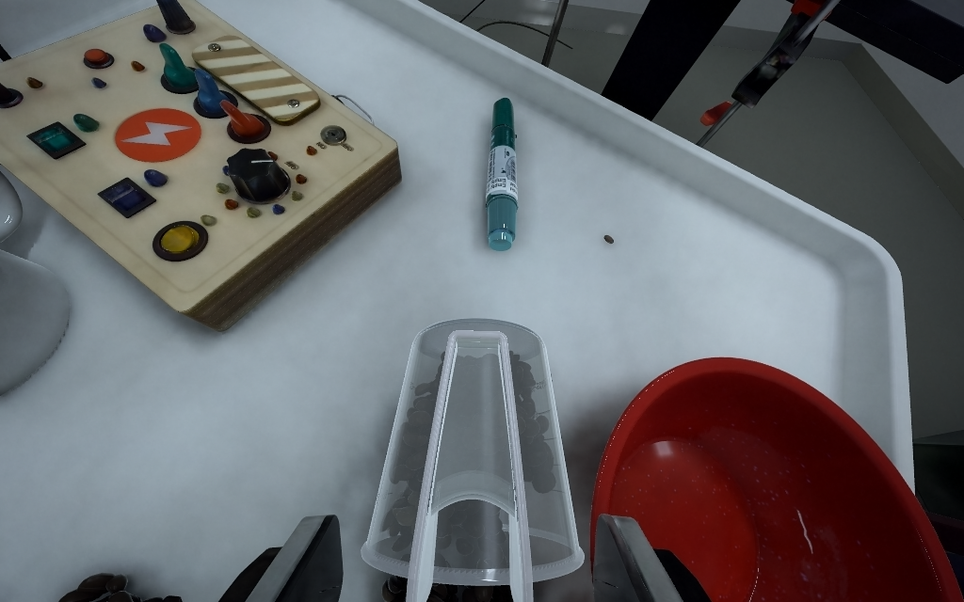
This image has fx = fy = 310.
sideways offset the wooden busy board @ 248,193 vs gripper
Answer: For the fingers to line up with the wooden busy board @ 248,193, the hand should shift 4.8in to the left.
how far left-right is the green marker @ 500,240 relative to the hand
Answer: Lining my fingers up with the green marker @ 500,240 takes a sideways move of 0.6in to the right.
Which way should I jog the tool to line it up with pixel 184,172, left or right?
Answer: In the photo, pixel 184,172 is found to the left of the gripper.
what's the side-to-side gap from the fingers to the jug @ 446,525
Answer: Seen from the wrist camera, the jug is offset from the fingertips by 0.3in to the left.
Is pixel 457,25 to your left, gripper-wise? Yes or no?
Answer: yes
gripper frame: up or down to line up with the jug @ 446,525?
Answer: For pointing at the jug @ 446,525, the required vertical shift in the gripper frame is down.
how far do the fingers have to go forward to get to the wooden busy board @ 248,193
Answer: Projected onto the approach axis, the distance from the fingertips to the wooden busy board @ 248,193 comes to 4.3in.
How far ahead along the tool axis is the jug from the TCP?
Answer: Measured along the approach axis, the fingertips are short of the jug by 0.6in.
